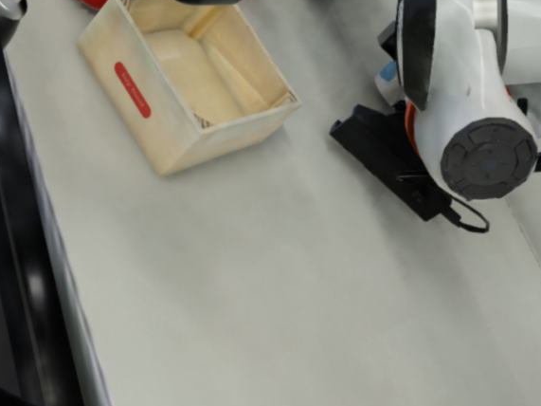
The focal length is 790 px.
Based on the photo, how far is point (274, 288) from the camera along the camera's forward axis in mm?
655

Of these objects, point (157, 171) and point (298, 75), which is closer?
point (157, 171)

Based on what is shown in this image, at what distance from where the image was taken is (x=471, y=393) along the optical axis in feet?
2.442

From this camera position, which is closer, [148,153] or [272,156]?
[148,153]

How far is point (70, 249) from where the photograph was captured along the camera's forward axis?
0.555 m

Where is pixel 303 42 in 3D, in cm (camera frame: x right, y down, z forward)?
(3.6, -17.5, 86.2)

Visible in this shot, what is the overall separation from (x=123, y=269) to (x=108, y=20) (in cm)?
19.8

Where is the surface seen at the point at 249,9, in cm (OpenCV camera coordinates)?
(-2.2, -20.2, 82.9)

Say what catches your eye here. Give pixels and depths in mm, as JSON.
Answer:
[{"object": "wooden open box", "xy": [241, 97], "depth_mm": 729}]

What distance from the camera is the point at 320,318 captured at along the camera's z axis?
26.43 inches

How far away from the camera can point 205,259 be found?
0.625 metres

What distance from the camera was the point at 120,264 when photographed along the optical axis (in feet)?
1.884

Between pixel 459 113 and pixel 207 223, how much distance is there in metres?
0.218

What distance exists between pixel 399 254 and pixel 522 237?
23.9 cm

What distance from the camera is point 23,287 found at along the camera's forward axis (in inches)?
12.78

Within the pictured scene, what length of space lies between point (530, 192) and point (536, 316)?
157 mm

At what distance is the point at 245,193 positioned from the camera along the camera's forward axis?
2.262 feet

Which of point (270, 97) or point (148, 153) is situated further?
point (270, 97)
